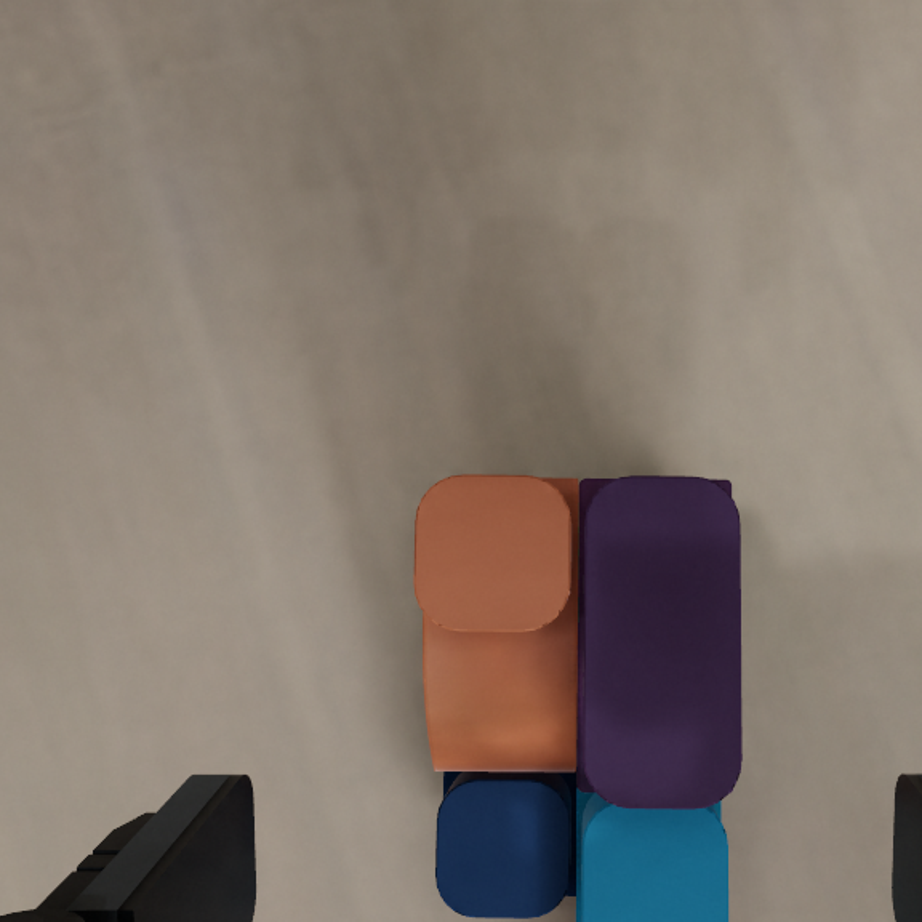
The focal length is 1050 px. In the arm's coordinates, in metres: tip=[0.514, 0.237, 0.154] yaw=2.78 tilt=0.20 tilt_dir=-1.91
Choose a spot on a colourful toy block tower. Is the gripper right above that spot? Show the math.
Colourful toy block tower: at (545, 757)
Going straight down, the gripper lands at: (577, 745)
Offset right in the picture: about -0.007 m
Offset up in the picture: about -0.005 m
Picture right, in the arm's axes = (cos(yaw), sin(yaw)) = (cos(2.78), sin(2.78)) = (-0.935, 0.354)
Picture up, in the arm's axes = (-sin(yaw), cos(yaw)) = (-0.354, -0.935)
Move = offset right * picture right + offset up * picture up = -0.007 * (-0.935, 0.354) + (-0.005) * (-0.354, -0.935) = (0.008, 0.002) m
New position = tip + move = (0.514, 0.237) + (0.008, 0.002) = (0.522, 0.239) m
Distance to move = sqrt(0.008^2 + 0.002^2) = 0.008 m
Lined up (within 0.02 m)? 0.008 < 0.02, so yes
